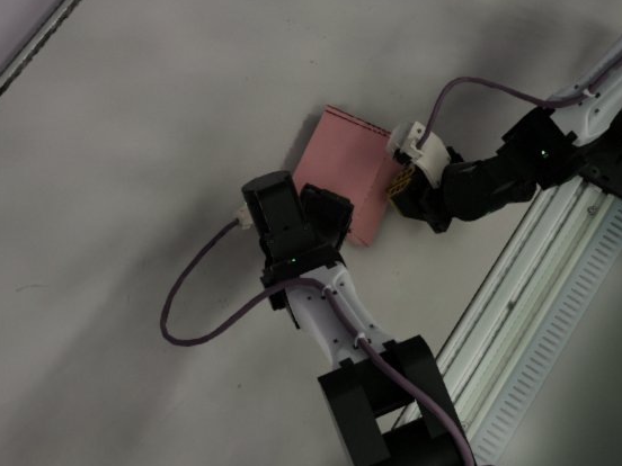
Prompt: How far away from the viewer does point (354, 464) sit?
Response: 24.9 inches

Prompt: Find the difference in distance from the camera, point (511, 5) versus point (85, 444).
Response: 7.3 inches

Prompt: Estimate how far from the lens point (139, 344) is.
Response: 42.6 inches

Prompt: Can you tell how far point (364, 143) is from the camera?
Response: 44.1 inches

